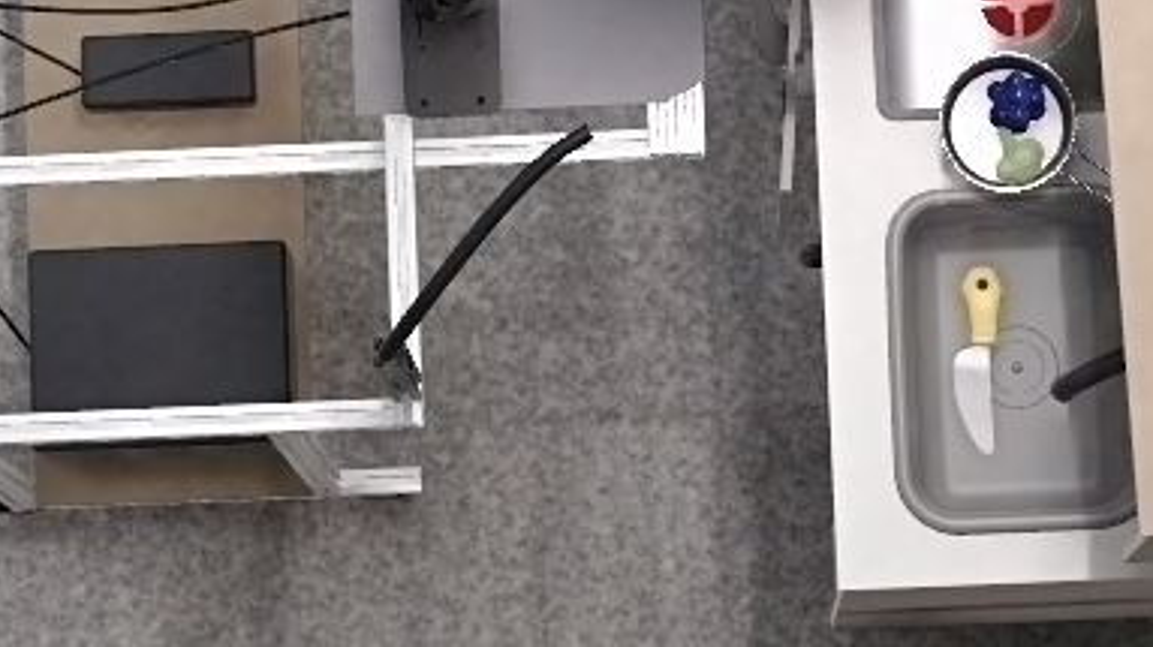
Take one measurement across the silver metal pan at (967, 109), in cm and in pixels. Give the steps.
Physical span ≈ 9.4 cm
Opposite edges: (1022, 192), (1036, 60)
Span in pixels = √((1036 − 1022)² + (192 − 60)²) = 133 px
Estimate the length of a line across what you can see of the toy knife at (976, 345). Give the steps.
Physical span ≈ 12.0 cm
Opposite edges: (972, 435), (981, 268)
Span in pixels = √((981 − 972)² + (435 − 268)²) = 167 px
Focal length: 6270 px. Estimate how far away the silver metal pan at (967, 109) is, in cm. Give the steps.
Depth = focal length × physical span / span in pixels = 6270 × 9.4 / 133 = 443.1 cm
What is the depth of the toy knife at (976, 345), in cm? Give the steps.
Depth = focal length × physical span / span in pixels = 6270 × 12.0 / 167 = 450.5 cm
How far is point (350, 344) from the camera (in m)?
5.13
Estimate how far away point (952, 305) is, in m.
4.51
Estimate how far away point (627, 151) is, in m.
4.48
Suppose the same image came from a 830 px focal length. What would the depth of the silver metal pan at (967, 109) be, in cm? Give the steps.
Depth = focal length × physical span / span in pixels = 830 × 9.4 / 133 = 58.7 cm
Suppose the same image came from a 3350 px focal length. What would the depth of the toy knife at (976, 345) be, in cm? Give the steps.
Depth = focal length × physical span / span in pixels = 3350 × 12.0 / 167 = 240.7 cm
